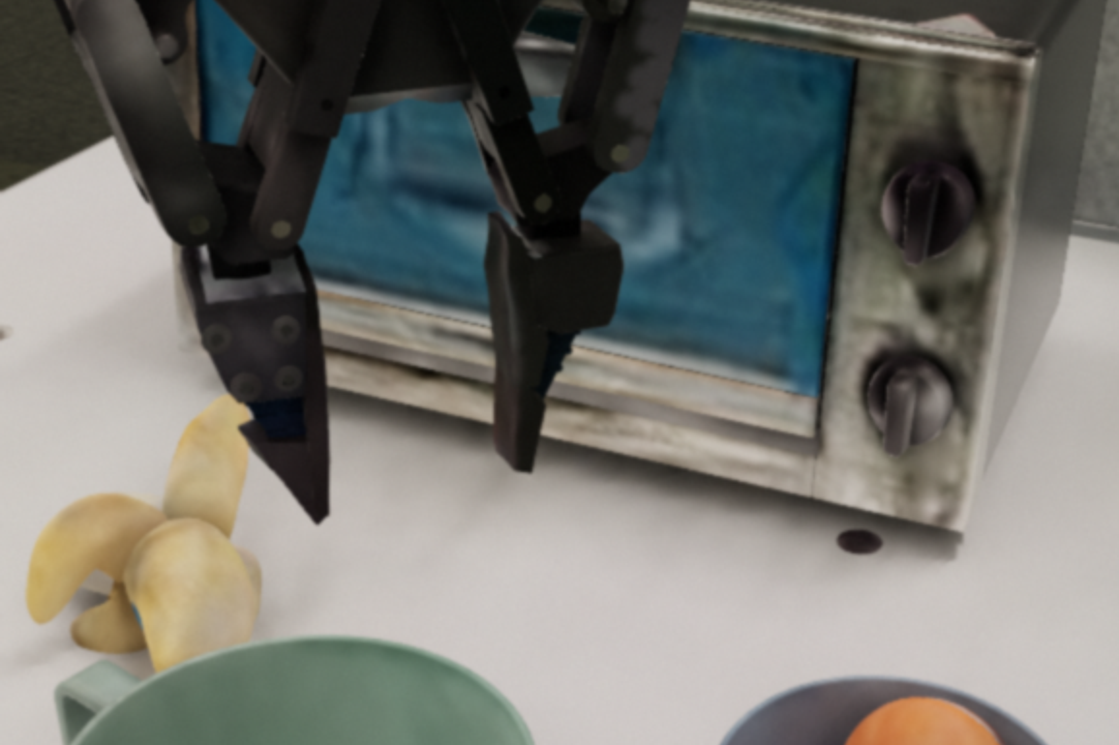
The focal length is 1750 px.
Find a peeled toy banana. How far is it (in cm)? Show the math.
Pixel: (192, 567)
Endpoints: (35, 545), (231, 530)
Size in pixels = sqrt((231 - 35)**2 + (545 - 530)**2) = 197 px
Physical size ~ 7.3 cm
Depth = focal length * physical size / size in pixels = 1750 * 7.3 / 197 = 64.8 cm
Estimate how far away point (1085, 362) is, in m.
0.897
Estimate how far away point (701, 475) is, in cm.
77.7
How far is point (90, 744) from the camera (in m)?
0.477
